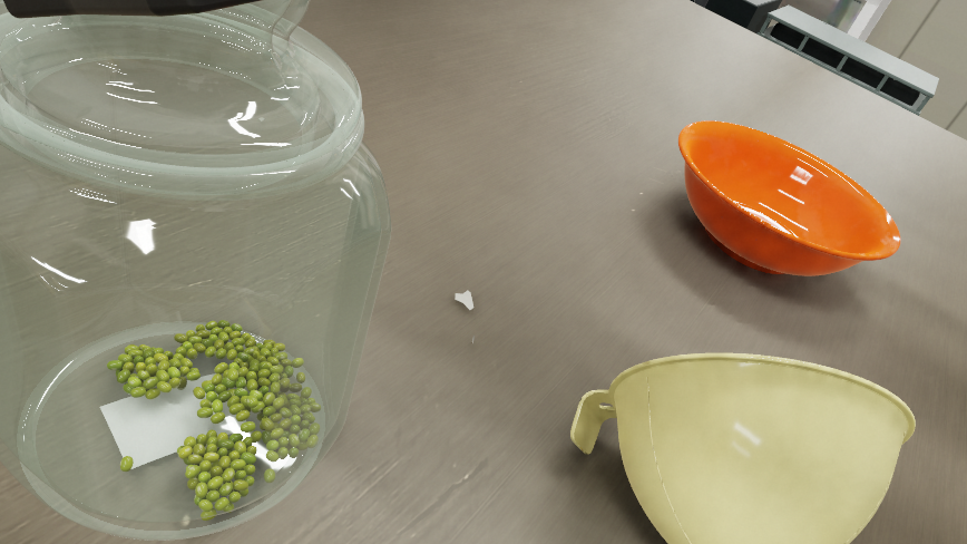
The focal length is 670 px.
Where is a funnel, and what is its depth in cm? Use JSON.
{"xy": [720, 474], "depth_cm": 23.3}
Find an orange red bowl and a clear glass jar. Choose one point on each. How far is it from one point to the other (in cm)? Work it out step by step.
Orange red bowl: at (790, 191), depth ≈ 55.9 cm
Clear glass jar: at (197, 401), depth ≈ 18.0 cm
Difference in the image plane ≈ 34.1 cm
Depth difference = 55.9 - 18.0 = 37.9 cm
Total distance = sqrt(difference in the image plane^2 + depth difference^2) = sqrt(34.1^2 + 37.9^2) = 51.0 cm
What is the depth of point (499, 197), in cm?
46.3
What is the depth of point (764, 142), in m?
0.557
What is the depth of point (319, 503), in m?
0.256
